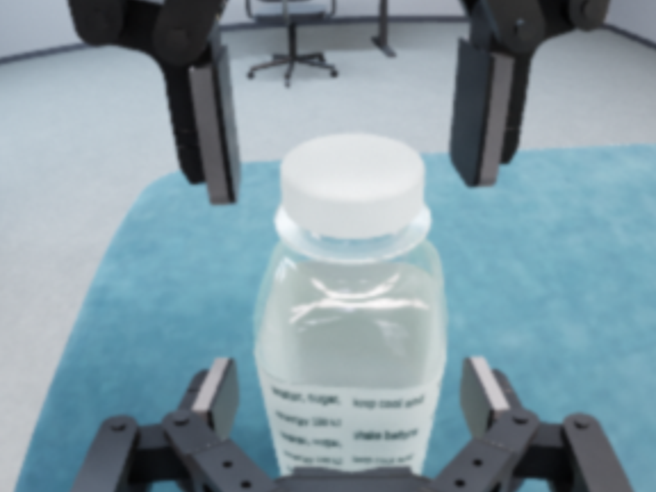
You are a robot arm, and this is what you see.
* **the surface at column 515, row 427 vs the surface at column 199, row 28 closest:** surface at column 199, row 28
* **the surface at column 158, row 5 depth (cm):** 9.5
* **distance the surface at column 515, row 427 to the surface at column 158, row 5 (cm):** 14.5
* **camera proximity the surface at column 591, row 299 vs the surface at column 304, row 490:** surface at column 304, row 490
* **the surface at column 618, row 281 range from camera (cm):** 35.1
